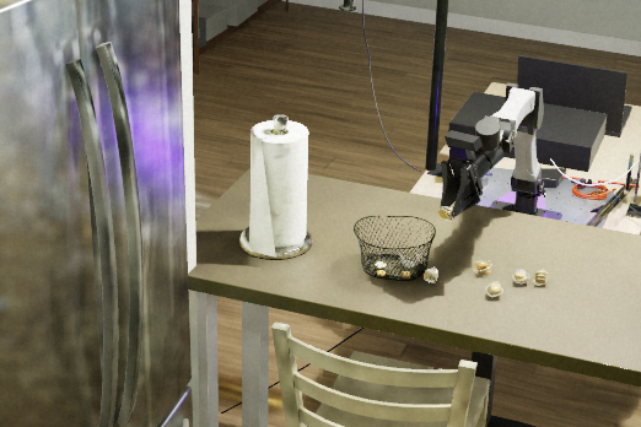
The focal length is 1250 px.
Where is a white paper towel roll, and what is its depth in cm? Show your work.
Pixel: (269, 157)
Edges: (250, 188), (306, 189)
Span in the image = sqrt((306 - 250)^2 + (189 - 188)^2) = 56 px
True span: about 13.8 cm
Distance = focal length * true span / span in the image = 1250 * 13.8 / 56 = 308.0 cm
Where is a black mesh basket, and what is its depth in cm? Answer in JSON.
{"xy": [420, 273], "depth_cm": 303.3}
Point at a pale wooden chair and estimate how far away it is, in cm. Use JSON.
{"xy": [427, 426], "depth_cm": 296.8}
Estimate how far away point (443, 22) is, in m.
3.645
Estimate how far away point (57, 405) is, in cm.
236.1
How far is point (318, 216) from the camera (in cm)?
328.3
